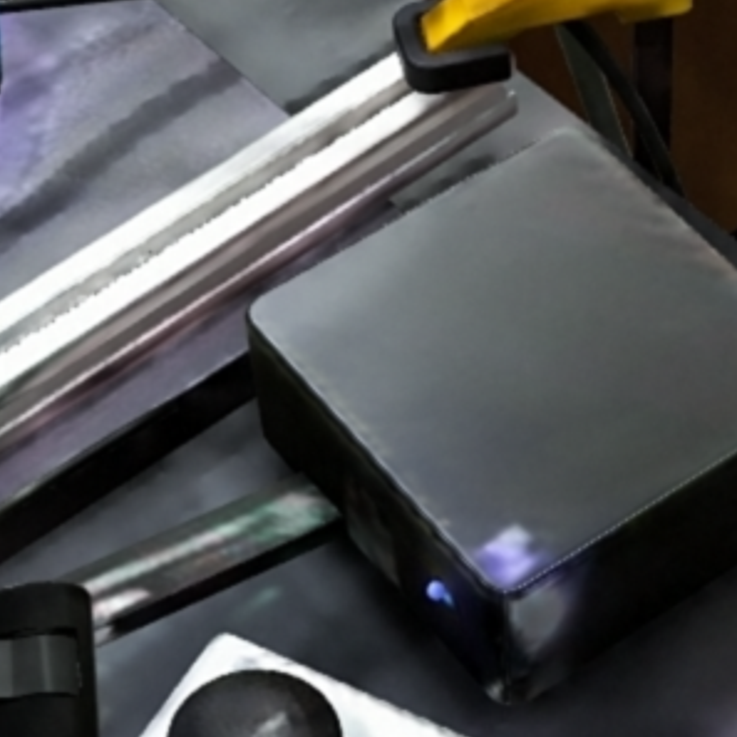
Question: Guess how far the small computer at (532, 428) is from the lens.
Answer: Roughly 65.1 cm

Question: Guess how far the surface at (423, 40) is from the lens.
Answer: Roughly 74.1 cm

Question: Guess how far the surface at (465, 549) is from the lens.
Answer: Roughly 62.9 cm

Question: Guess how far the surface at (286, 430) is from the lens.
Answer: Roughly 69.6 cm

